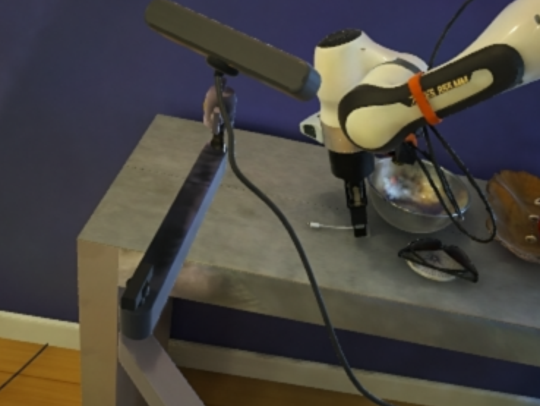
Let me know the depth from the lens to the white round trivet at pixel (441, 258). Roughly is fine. 110 cm.
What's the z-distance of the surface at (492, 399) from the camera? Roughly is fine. 176 cm.
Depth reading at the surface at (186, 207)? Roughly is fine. 52 cm.
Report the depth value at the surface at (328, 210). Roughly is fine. 119 cm.
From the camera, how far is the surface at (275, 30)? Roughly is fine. 125 cm.
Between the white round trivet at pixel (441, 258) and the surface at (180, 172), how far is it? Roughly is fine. 50 cm.
